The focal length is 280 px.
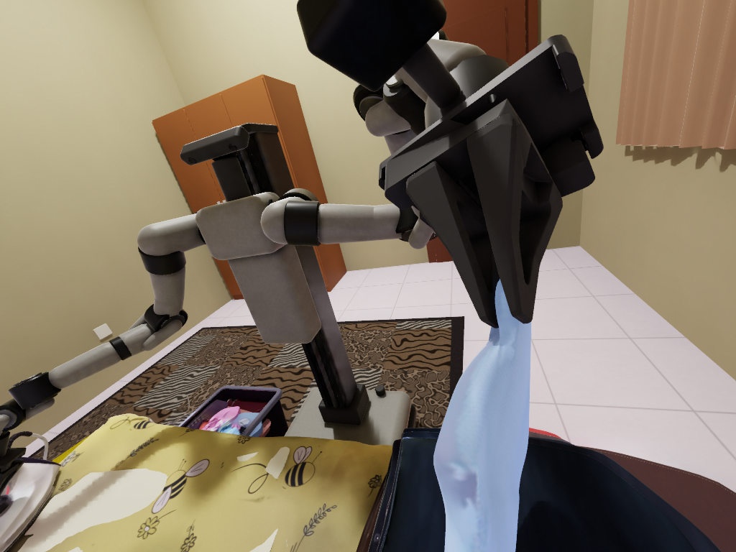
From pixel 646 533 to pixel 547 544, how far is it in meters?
0.105

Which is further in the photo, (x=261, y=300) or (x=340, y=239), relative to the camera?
(x=261, y=300)

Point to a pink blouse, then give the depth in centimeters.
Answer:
[217,420], 115.3 centimeters

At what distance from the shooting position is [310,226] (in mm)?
518

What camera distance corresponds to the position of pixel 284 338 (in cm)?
78.8

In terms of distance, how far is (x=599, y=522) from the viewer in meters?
0.324

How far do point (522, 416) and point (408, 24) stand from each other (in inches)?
7.51

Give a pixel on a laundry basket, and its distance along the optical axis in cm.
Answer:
(266,394), 130.3 cm

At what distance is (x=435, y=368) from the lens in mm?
1493

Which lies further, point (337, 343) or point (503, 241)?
point (337, 343)

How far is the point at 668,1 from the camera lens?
114.9cm

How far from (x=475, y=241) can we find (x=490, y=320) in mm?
61

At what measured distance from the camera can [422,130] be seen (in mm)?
230

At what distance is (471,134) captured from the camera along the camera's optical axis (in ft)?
0.403

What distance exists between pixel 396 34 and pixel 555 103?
0.264ft

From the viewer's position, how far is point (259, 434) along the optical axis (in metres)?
1.128

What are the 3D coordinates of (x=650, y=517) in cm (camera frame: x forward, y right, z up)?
(31.7, 32.0, -27.4)

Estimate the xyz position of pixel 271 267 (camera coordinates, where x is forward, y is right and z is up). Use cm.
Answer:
(69.6, -24.0, 2.1)

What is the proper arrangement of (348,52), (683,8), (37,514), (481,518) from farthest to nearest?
1. (683,8)
2. (37,514)
3. (348,52)
4. (481,518)
